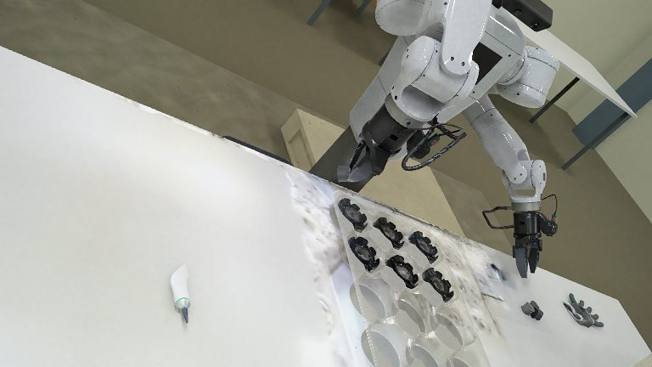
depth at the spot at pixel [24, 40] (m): 2.62
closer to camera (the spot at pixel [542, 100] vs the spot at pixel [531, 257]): spot at pixel [542, 100]
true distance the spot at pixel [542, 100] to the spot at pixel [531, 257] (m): 0.49
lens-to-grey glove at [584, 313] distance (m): 1.96
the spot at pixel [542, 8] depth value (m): 1.35
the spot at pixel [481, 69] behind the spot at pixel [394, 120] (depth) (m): 0.39
